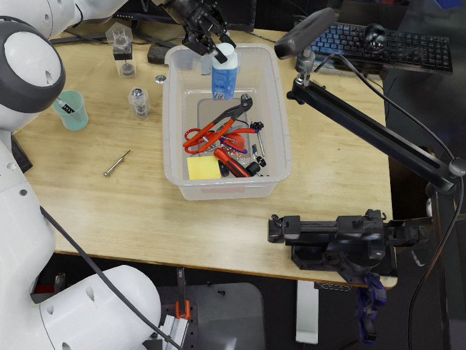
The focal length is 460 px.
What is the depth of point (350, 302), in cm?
177.1
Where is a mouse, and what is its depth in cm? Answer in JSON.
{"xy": [377, 40], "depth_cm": 122.8}
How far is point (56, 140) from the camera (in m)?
1.161
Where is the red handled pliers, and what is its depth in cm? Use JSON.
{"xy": [235, 112], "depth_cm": 119.1}
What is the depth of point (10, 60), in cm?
50.3
